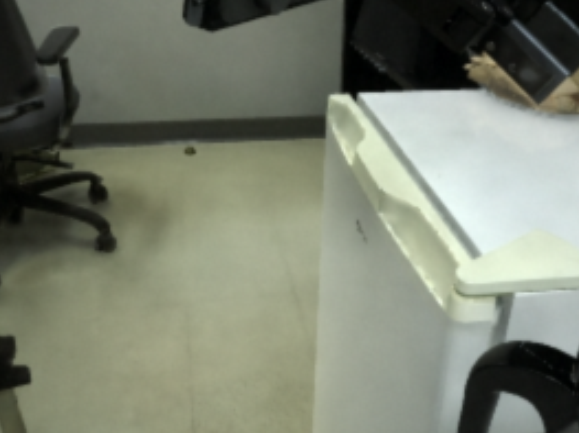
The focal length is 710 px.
Operator: Which has the larger distance to the camera, pixel <485, 304> or pixel <386, 363>?
Robot: pixel <386, 363>
Operator: Let me know the depth of pixel <234, 3>. In centimeters, please. Number only.
Robot: 39.5
Operator: What distance is pixel <199, 20> from the camera at, in centimeters? Number only.
Robot: 39.0
Operator: How far off is pixel <58, 80> from whoever took this picture, in centimeters? Number only.
Robot: 214.8
